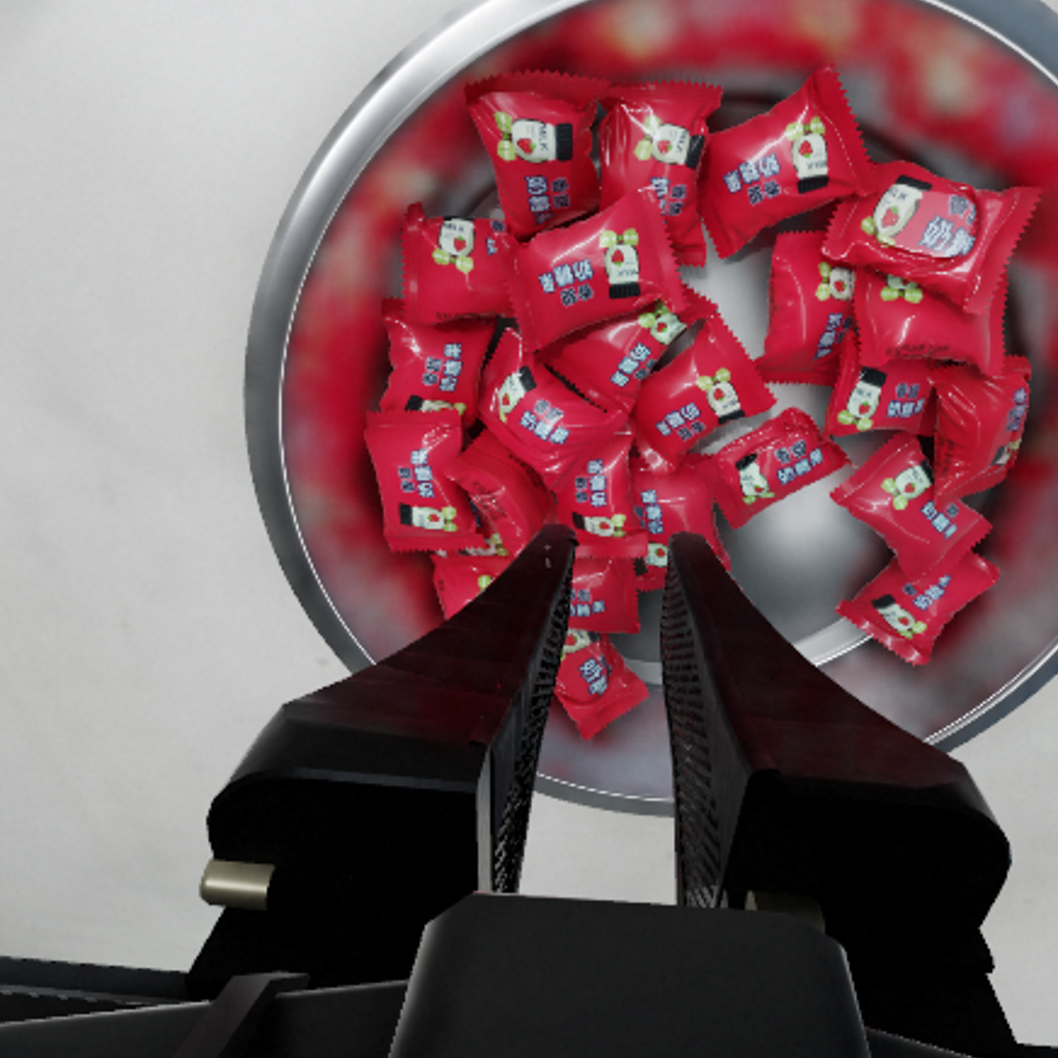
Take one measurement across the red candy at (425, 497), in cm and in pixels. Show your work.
True size ≈ 4.3 cm
Edge pixels: (409, 410), (436, 550)
Size in pixels = √((436 - 409)² + (550 - 410)²) = 143 px
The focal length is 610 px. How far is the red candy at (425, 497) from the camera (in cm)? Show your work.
Distance = focal length · true size / size in pixels = 610 · 4.3 / 143 = 18.3 cm
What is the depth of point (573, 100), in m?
0.129
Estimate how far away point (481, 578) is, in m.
0.186
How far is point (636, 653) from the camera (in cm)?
21.5
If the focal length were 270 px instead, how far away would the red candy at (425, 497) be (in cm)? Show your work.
Distance = focal length · true size / size in pixels = 270 · 4.3 / 143 = 8.1 cm
